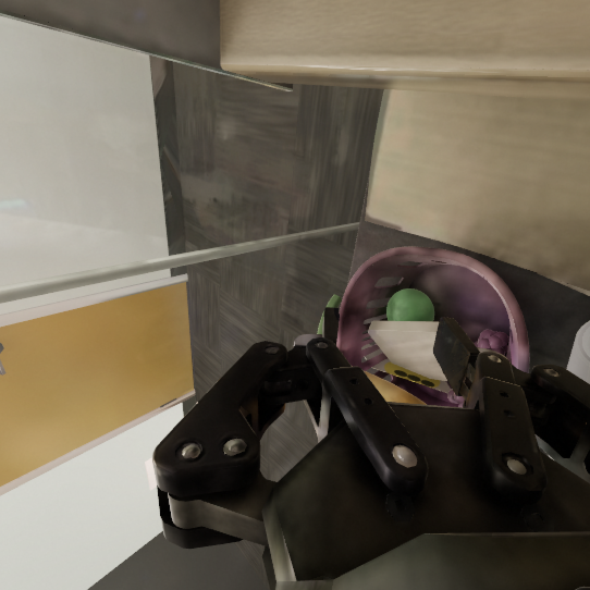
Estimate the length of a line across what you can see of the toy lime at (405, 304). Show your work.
True size ≈ 4.4 cm
Endpoints: (387, 304), (433, 305)
Size in pixels = √((433 − 387)² + (305 − 304)²) = 46 px
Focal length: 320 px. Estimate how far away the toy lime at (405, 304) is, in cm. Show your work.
Distance = focal length × true size ÷ size in pixels = 320 × 4.4 ÷ 46 = 30.6 cm
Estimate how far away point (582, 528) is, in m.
0.065
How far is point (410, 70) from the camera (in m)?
0.088
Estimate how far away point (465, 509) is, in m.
0.067
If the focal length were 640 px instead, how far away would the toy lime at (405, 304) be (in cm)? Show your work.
Distance = focal length × true size ÷ size in pixels = 640 × 4.4 ÷ 46 = 61.2 cm
